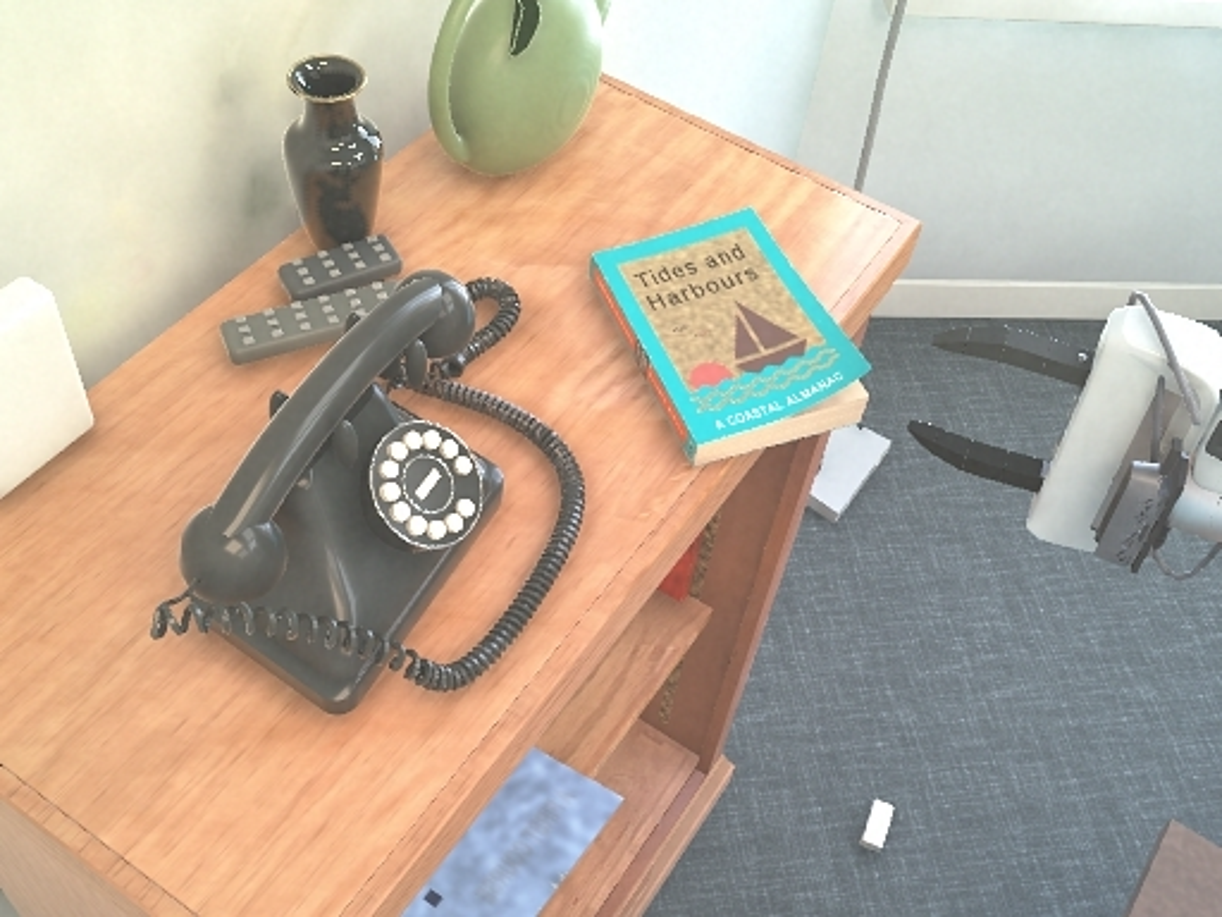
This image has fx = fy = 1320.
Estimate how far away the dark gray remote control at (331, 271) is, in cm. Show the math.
Actual span ≈ 8.6 cm
Edge pixels: (283, 286), (395, 252)
Span in pixels = √((395 − 283)² + (286 − 252)²) = 117 px
Distance from the camera = focal length × actual span / span in pixels = 1320 × 8.6 / 117 = 97.0 cm
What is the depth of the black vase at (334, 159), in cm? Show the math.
Actual span ≈ 13.6 cm
Edge pixels: (310, 57), (354, 241)
Span in pixels = √((354 − 310)² + (241 − 57)²) = 189 px
Distance from the camera = focal length × actual span / span in pixels = 1320 × 13.6 / 189 = 95.0 cm
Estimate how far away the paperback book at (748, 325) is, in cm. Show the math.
Actual span ≈ 14.1 cm
Edge pixels: (647, 381), (811, 291)
Span in pixels = √((811 − 647)² + (381 − 291)²) = 187 px
Distance from the camera = focal length × actual span / span in pixels = 1320 × 14.1 / 187 = 99.5 cm
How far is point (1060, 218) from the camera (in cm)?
242.0
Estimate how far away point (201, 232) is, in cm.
100.6
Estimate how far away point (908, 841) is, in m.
1.89
